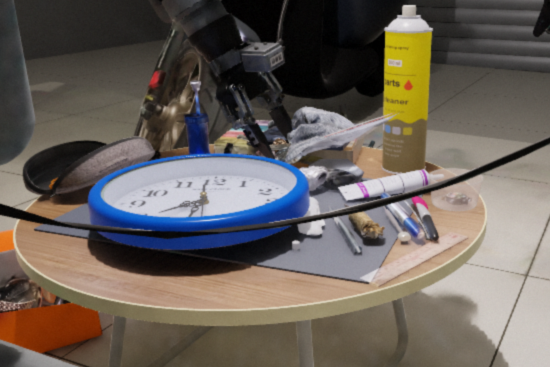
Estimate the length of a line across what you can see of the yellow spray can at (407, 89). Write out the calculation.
Physical span ≈ 6.3 cm
Opposite edges: (384, 88), (428, 90)
Span in the image = √((428 − 384)² + (90 − 88)²) = 44 px
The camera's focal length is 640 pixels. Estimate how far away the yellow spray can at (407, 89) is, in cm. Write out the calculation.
Distance from the camera = focal length × physical span ÷ span in the image = 640 × 6.3 ÷ 44 = 91.6 cm
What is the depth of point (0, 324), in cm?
93.7
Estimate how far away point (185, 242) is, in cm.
62.2
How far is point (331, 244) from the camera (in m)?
0.696
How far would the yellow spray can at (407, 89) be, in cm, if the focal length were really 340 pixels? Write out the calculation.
Distance from the camera = focal length × physical span ÷ span in the image = 340 × 6.3 ÷ 44 = 48.7 cm
